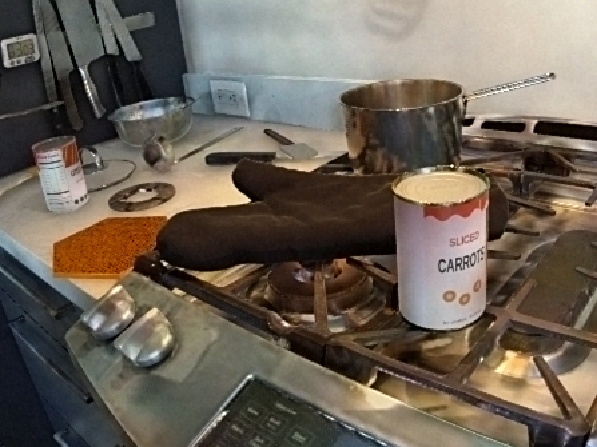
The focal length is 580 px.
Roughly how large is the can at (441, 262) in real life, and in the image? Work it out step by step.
Real size ≈ 13.4 cm
Endpoints: (441, 165), (441, 333)
Apparent size = 333 − 165 = 168 px
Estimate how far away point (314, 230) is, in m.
0.553
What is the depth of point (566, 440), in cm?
29.9
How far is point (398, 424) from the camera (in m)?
0.359
